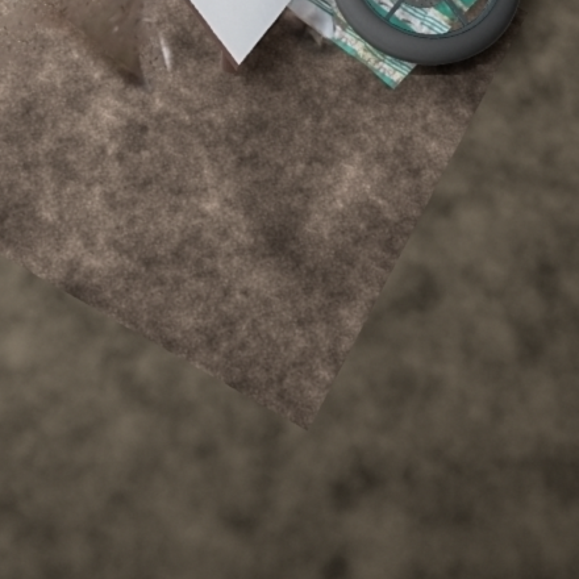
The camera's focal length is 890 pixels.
The point at [258, 21] has a depth from the camera of 2.2 m.
From the viewpoint of this photo, the point at [390, 55] is 2.3 m away.
The straight-line distance between the point at [384, 53] and the point at [220, 0] is 0.5 m.
The camera depth at the point at [233, 3] is 2.2 m.
The Euclidean distance from the point at [390, 55] to the point at [258, 21] measures 0.4 m.
The distance between the lens and the point at [423, 33] is 2.3 m.
Straight-line distance, the point at [423, 33] to the point at [205, 12]: 0.6 m.
